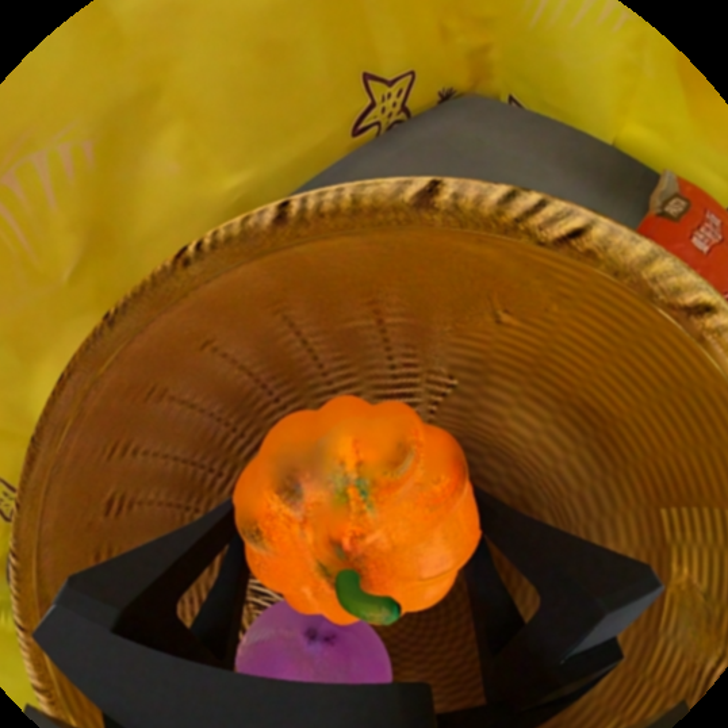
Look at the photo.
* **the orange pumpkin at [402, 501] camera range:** 74 millimeters
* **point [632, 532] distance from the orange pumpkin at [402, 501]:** 107 millimeters
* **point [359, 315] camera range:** 119 millimeters
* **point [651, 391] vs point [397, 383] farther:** point [397, 383]
